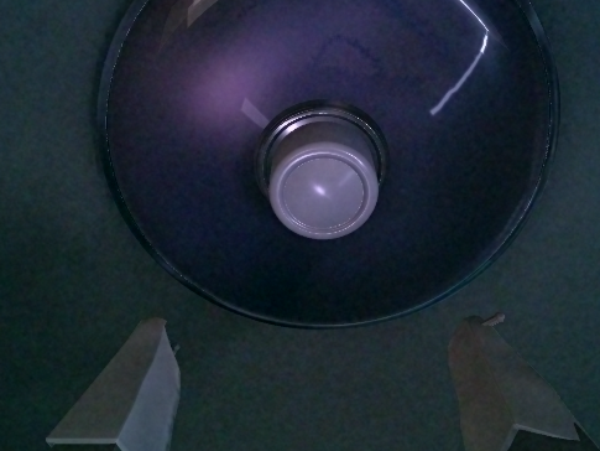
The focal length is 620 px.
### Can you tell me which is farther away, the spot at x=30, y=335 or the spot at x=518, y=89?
It would be the spot at x=30, y=335.

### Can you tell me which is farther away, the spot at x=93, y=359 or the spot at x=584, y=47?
It would be the spot at x=93, y=359.

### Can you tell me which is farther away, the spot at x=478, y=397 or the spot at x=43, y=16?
It would be the spot at x=43, y=16.

